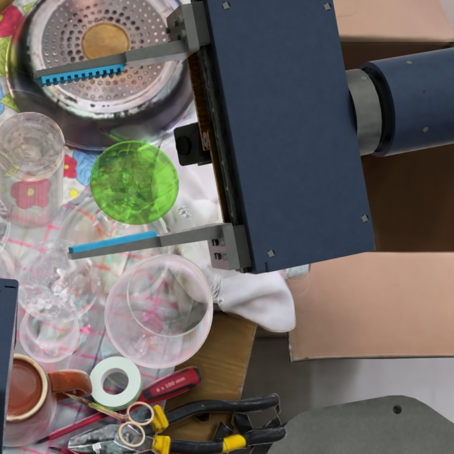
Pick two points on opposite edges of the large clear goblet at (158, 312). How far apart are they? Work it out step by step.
Actual size ≈ 9.6 cm
Opposite edges: (131, 361), (189, 260)
Size in the image = √((189 - 131)² + (361 - 260)²) = 116 px
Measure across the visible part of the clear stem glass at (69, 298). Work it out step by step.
Actual size ≈ 5.9 cm
Opposite edges: (20, 304), (97, 296)
Size in the image = √((97 - 20)² + (304 - 296)²) = 77 px
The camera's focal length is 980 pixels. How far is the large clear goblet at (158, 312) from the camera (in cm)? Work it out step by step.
Depth = focal length × actual size / size in the image = 980 × 9.6 / 116 = 81.1 cm
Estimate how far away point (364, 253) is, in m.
1.326
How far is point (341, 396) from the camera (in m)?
1.737
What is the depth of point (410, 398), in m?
1.334
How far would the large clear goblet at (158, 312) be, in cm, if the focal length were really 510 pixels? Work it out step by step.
Depth = focal length × actual size / size in the image = 510 × 9.6 / 116 = 42.2 cm
